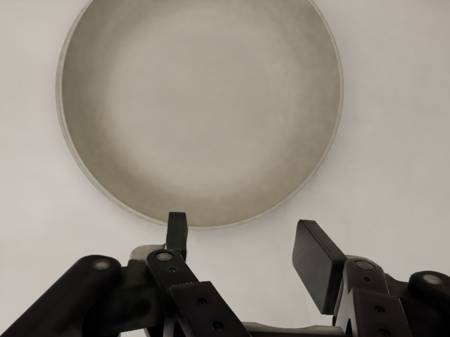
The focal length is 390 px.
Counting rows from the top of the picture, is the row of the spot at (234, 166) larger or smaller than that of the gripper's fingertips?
smaller
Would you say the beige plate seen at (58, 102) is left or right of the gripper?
left
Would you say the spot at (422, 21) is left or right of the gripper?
right
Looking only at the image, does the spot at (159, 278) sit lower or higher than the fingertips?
lower
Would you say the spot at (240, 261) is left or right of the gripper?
right
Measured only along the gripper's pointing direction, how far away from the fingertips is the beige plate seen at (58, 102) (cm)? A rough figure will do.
14 centimetres
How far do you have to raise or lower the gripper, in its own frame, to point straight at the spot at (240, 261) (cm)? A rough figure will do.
10 centimetres down
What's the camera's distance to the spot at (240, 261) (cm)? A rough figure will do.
35 centimetres
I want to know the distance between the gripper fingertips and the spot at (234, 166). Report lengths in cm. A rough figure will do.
17 centimetres
